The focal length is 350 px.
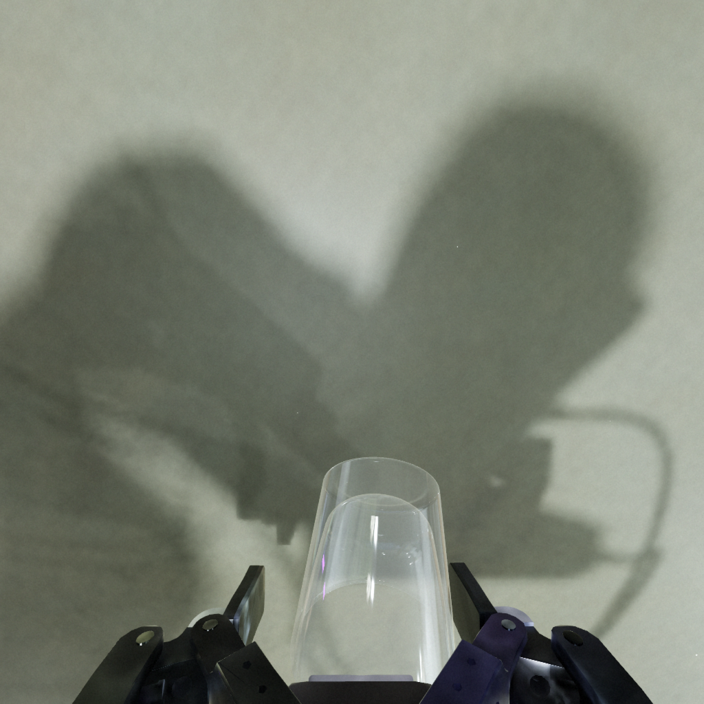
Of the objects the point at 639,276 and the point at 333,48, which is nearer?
the point at 333,48

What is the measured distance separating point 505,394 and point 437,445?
1.65 inches

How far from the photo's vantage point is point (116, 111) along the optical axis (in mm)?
137

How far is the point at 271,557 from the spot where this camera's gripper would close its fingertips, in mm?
53

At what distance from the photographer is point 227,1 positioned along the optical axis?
0.417ft

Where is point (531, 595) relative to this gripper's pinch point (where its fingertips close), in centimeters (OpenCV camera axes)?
(10.3, 3.4, 3.0)

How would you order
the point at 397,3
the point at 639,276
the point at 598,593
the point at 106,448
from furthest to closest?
the point at 598,593
the point at 106,448
the point at 639,276
the point at 397,3

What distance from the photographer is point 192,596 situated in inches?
7.98

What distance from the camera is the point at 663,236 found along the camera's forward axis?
14.9cm

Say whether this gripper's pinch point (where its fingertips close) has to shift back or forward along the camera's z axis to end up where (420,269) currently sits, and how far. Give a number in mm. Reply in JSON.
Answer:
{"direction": "back", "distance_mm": 20}

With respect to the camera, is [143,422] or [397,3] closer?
[397,3]

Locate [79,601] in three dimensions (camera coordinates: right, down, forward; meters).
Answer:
(-0.160, 0.146, 0.204)

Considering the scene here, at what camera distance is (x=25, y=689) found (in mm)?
223

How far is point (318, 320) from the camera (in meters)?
0.159

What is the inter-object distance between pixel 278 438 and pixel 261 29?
17.0 centimetres

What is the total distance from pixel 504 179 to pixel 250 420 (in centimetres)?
15.7

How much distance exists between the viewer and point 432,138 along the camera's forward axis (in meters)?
0.139

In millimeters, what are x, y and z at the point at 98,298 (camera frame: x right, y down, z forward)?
(-114, -24, 156)

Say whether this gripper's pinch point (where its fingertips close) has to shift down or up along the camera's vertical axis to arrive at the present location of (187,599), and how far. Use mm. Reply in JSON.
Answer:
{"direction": "down", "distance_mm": 36}

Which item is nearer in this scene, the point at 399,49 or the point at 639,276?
the point at 399,49

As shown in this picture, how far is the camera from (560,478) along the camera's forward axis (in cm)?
18.2

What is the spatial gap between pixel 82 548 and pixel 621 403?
0.296 metres

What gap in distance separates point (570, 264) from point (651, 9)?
3.63 inches

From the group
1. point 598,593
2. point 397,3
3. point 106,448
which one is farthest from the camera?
point 598,593

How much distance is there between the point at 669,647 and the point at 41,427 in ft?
1.252

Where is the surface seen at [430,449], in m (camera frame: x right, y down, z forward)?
(0.040, 0.050, 0.177)

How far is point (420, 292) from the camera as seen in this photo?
0.156 m
